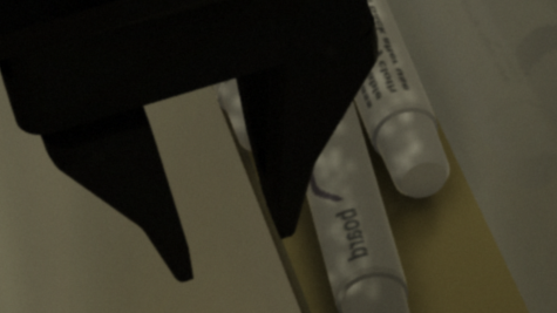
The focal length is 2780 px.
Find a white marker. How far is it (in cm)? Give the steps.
Location: (352, 278)
Opposite edges: (321, 250), (391, 229)
Size in the image = √((391 − 321)² + (250 − 229)²) = 73 px
Physical size ≈ 1.8 cm
Depth = focal length × physical size ÷ size in the image = 2780 × 1.8 ÷ 73 = 68.5 cm
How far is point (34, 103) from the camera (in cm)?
52.4
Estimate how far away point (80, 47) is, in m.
0.519
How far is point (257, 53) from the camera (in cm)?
53.1
